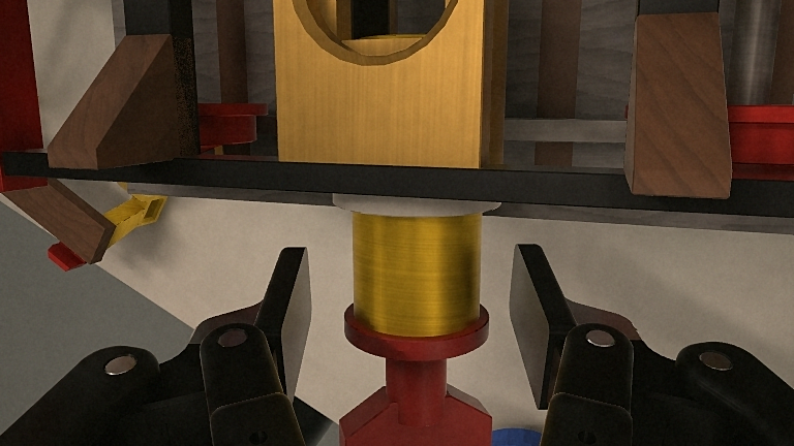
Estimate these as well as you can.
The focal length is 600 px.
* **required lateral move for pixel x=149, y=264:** left
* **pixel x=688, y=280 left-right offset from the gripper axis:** right: 12.4cm
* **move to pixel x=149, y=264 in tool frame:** left: 15.0cm; down: 9.6cm; forward: 17.1cm
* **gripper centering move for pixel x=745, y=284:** right: 14.5cm; down: 5.4cm
